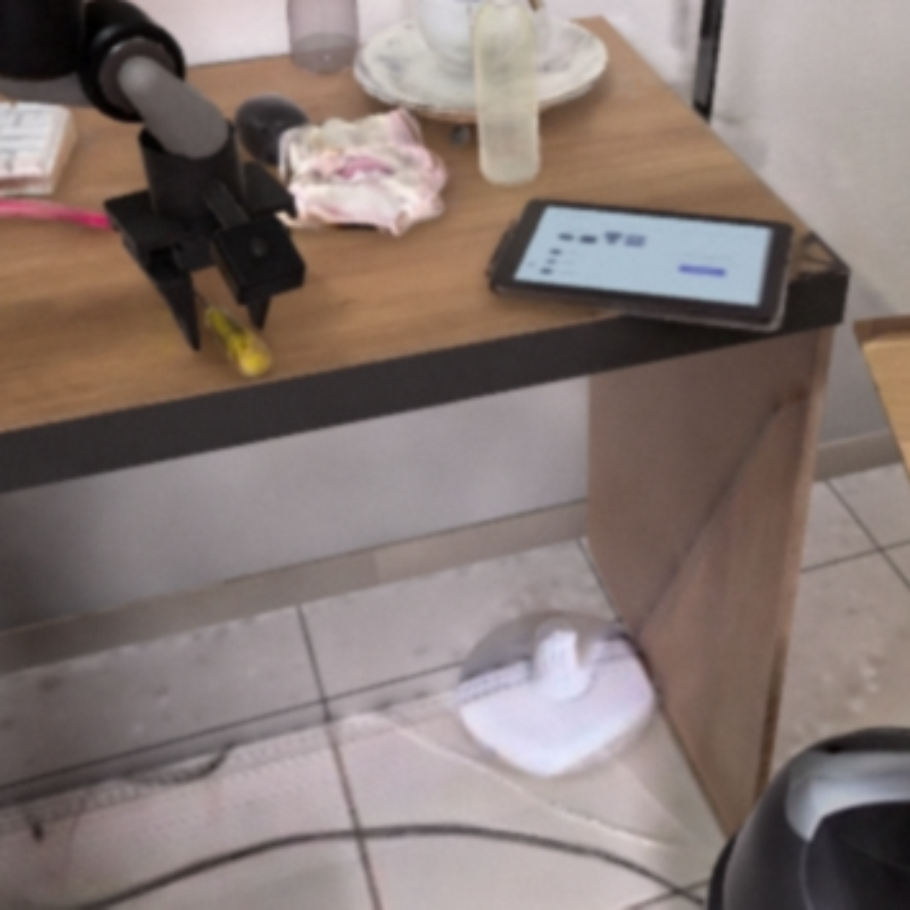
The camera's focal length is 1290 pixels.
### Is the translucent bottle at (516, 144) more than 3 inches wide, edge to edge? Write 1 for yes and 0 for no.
0

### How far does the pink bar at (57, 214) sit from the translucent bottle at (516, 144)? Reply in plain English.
Just about 14.1 inches.

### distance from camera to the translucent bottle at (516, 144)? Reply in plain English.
Somewhere near 40.5 inches.

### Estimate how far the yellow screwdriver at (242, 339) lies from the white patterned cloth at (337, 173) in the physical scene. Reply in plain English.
It comes to 8.7 inches.

